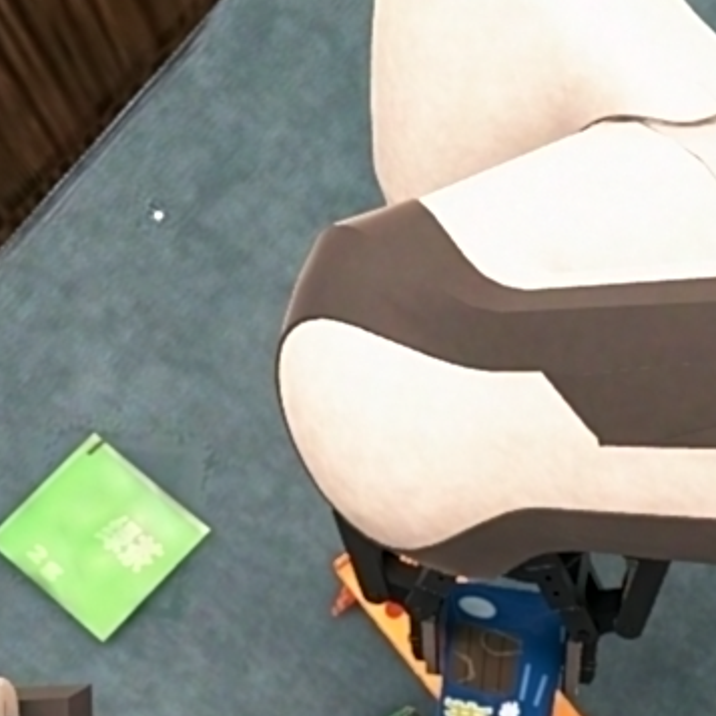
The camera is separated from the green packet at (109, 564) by 908 mm.
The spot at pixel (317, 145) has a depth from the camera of 1014 mm.
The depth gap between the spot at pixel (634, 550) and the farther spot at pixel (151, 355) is 632 mm.
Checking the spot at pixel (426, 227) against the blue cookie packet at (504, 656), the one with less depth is the spot at pixel (426, 227).
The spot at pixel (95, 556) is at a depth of 911 mm.
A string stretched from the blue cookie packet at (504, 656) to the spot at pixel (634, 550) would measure 328 mm.
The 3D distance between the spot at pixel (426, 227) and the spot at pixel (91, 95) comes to 1278 mm.
